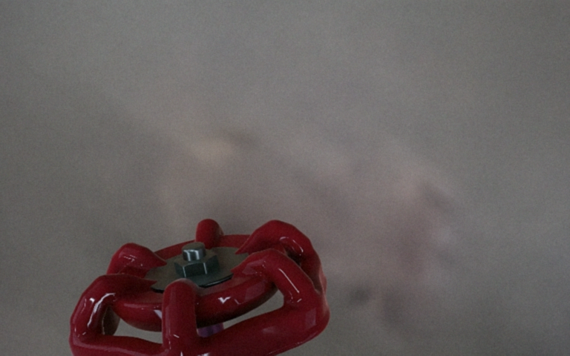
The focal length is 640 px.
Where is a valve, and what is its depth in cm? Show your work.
Position in the image: (247, 277)
Edges: (87, 287), (326, 287)
Size in the image = 326 - 87 = 239 px
True size ~ 4.5 cm
Distance = focal length * true size / size in the image = 640 * 4.5 / 239 = 12.1 cm
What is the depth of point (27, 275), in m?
0.22
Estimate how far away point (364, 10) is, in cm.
20.7
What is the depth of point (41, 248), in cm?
21.6
